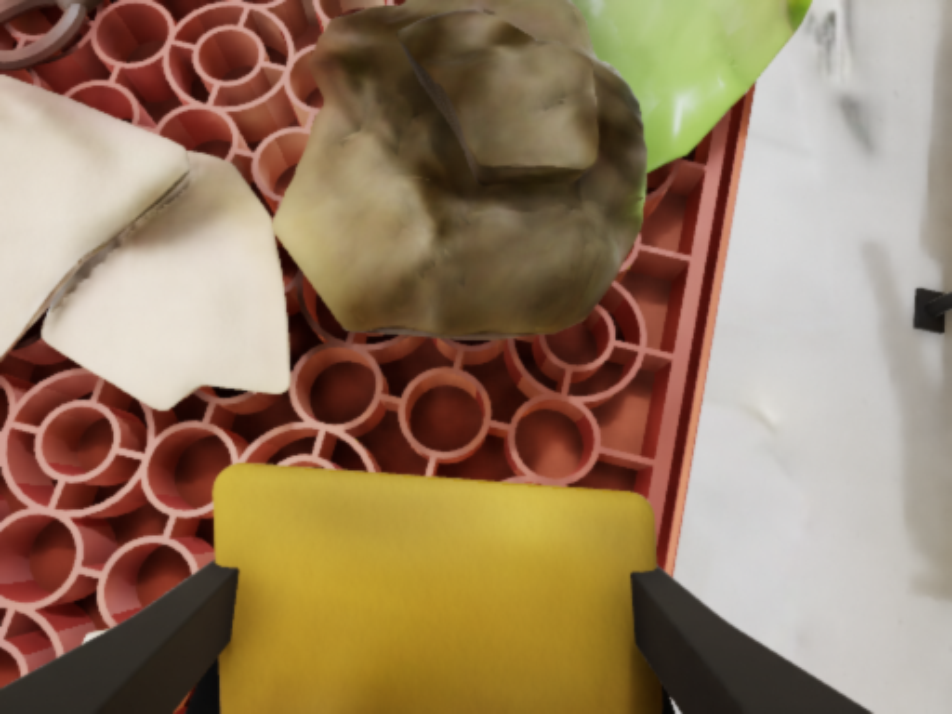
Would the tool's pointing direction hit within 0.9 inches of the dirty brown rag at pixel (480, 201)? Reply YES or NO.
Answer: NO
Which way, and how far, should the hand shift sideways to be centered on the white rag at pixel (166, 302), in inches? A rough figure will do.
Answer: Left by 3 inches
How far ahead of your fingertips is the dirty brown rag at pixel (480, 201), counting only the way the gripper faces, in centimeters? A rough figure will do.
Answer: 9 centimeters
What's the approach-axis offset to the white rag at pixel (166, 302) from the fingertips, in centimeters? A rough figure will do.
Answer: 9 centimeters
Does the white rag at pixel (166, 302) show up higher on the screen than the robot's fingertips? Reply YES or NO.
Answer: YES
